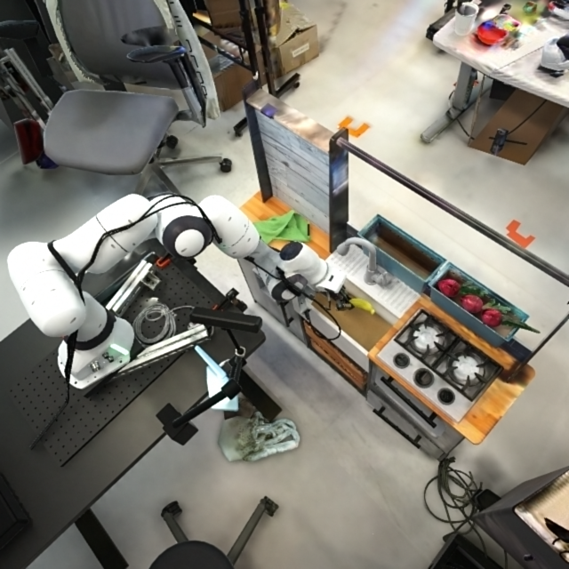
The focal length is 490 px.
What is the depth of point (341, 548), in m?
1.762
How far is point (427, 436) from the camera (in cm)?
171.0
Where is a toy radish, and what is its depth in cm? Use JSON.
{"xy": [475, 301], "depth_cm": 135.8}
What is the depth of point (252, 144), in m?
1.565
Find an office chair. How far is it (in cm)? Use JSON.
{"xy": [83, 119], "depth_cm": 241.9}
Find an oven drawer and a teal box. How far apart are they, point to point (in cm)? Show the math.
Oven drawer: pixel (382, 408), depth ≈ 181.1 cm
Teal box: pixel (403, 266), depth ≈ 144.0 cm
Gap in the image plane ≈ 51.4 cm
Depth gap = 181.1 - 144.0 = 37.1 cm
Distance = √(gap in the image plane² + depth gap²) = √(51.4² + 37.1²) = 63.4 cm
